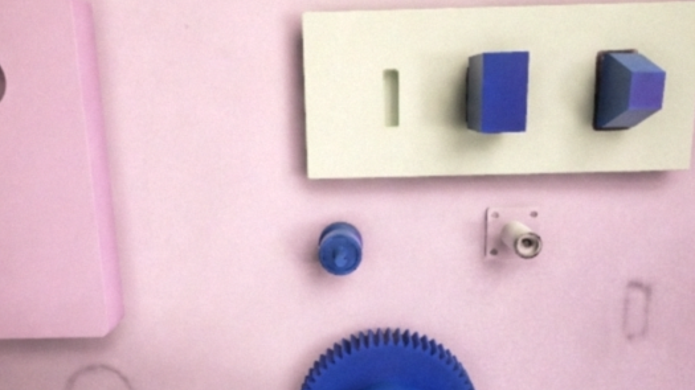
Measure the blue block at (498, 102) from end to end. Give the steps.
True size ≈ 2.1 cm
Edge pixels: (498, 51), (498, 132)
Size in pixels = 132 − 51 = 81 px
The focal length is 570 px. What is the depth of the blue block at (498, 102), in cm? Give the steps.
Distance = focal length × true size ÷ size in pixels = 570 × 2.1 ÷ 81 = 14.8 cm
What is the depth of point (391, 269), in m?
0.189
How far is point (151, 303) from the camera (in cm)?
19.3
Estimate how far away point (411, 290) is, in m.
0.191
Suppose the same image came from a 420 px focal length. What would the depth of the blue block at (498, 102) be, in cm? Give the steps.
Distance = focal length × true size ÷ size in pixels = 420 × 2.1 ÷ 81 = 10.9 cm
